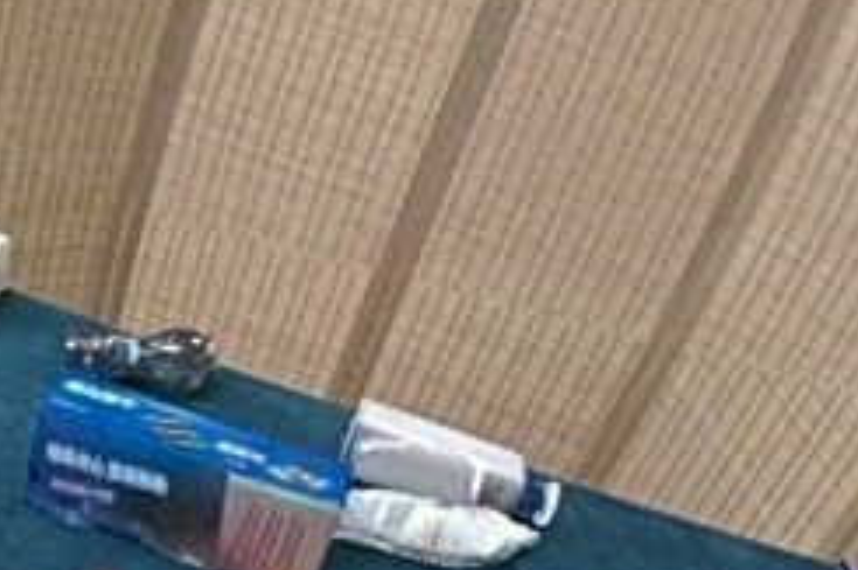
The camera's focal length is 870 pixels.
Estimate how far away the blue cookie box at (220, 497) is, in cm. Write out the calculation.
True size ≈ 21.1 cm
Endpoints: (31, 432), (332, 536)
Apparent size = √((332 - 31)² + (536 - 432)²) = 318 px
Distance from the camera = focal length × true size / apparent size = 870 × 21.1 / 318 = 57.7 cm
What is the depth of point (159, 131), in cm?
145.1
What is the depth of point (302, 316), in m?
1.56
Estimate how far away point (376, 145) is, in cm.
140.7
